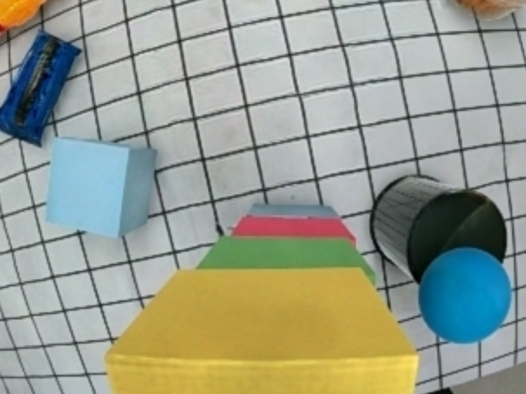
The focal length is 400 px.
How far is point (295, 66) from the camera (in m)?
0.333
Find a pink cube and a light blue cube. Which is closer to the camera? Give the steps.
Pink cube: at (334, 229), depth ≈ 24.0 cm
Light blue cube: at (117, 170), depth ≈ 27.9 cm
Compare the depths: 24.0 < 27.9
Answer: pink cube
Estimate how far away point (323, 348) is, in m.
0.084
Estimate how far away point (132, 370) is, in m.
0.079
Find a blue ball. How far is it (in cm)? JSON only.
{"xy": [466, 294], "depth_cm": 20.5}
